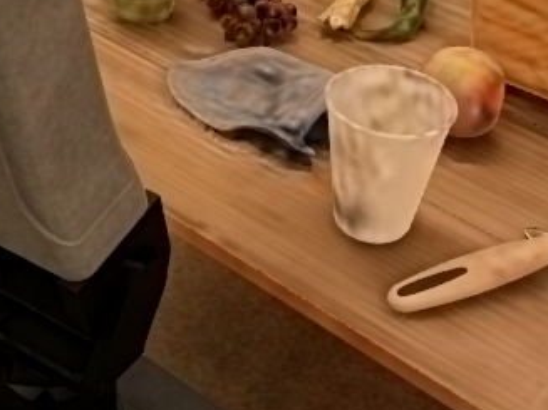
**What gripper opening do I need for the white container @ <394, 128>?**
0.071 meters

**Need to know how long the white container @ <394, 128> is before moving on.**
0.120 meters

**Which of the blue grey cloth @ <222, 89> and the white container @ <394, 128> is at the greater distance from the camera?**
the blue grey cloth

